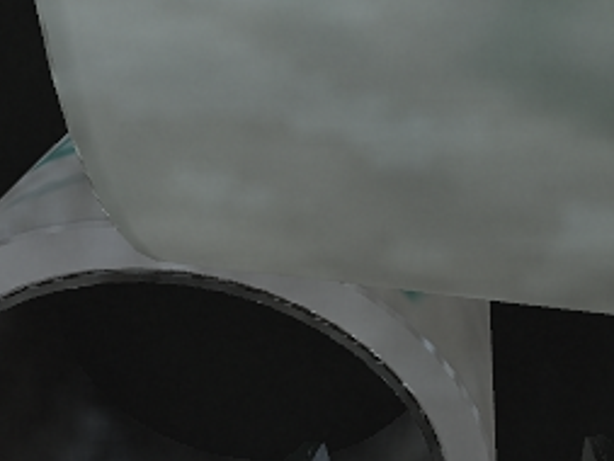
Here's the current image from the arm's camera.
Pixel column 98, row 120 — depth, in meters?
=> approximately 0.066 m
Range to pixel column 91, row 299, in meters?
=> approximately 0.188 m
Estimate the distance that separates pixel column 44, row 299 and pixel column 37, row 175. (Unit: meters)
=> approximately 0.045 m
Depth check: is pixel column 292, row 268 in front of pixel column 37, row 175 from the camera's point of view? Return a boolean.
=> true
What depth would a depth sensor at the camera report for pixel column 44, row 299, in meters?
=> approximately 0.185 m
